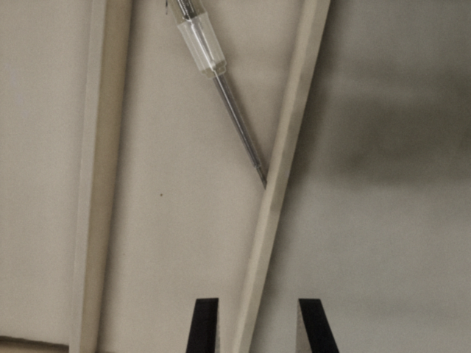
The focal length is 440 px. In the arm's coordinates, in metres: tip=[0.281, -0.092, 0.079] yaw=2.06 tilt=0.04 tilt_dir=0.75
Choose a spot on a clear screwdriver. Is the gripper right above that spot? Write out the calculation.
Clear screwdriver: at (188, 13)
Going straight down, the gripper lands at: (246, 207)
Offset right in the picture ~ -0.027 m
Offset up in the picture ~ 0.097 m
Picture right, in the arm's axes = (cos(yaw), sin(yaw)) = (cos(2.06), sin(2.06)) = (-0.470, 0.883)
Picture up, in the arm's axes = (-sin(yaw), cos(yaw)) = (-0.883, -0.470)
Move = offset right * picture right + offset up * picture up = -0.027 * (-0.470, 0.883) + 0.097 * (-0.883, -0.470) = (-0.073, -0.069) m
Target = tip + move = (0.281, -0.092) + (-0.073, -0.069) = (0.208, -0.161) m
Distance to move = sqrt((-0.073)**2 + (-0.069)**2) = 0.100 m
Lined up (within 0.02 m)? 0.100 >= 0.02, so no
